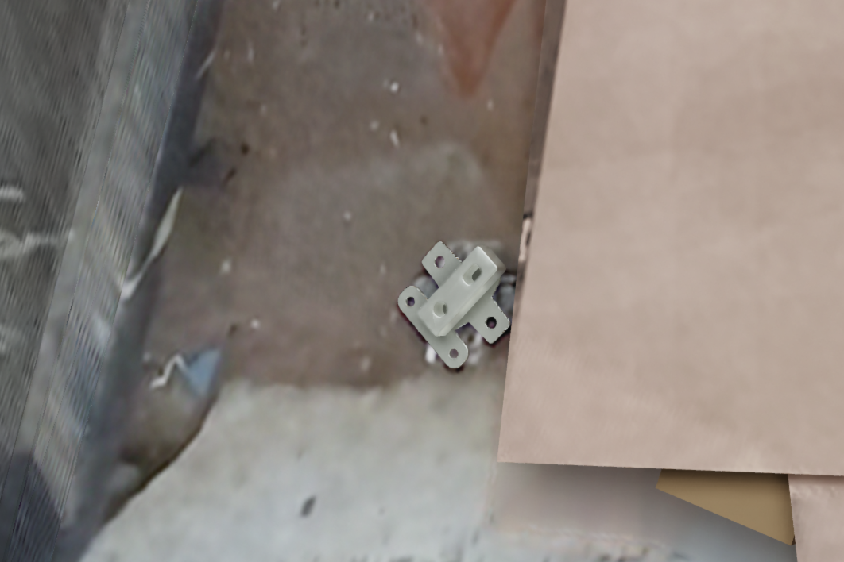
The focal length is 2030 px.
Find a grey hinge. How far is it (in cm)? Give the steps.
Position in the image: (437, 316)
Endpoints: (426, 255), (496, 340)
Size in pixels = sqrt((496 - 426)^2 + (340 - 255)^2) = 110 px
True size: about 5.8 cm
Distance = focal length * true size / size in pixels = 2030 * 5.8 / 110 = 107.0 cm
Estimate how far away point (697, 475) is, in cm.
92.4
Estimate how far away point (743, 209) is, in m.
0.909
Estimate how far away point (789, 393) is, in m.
0.891
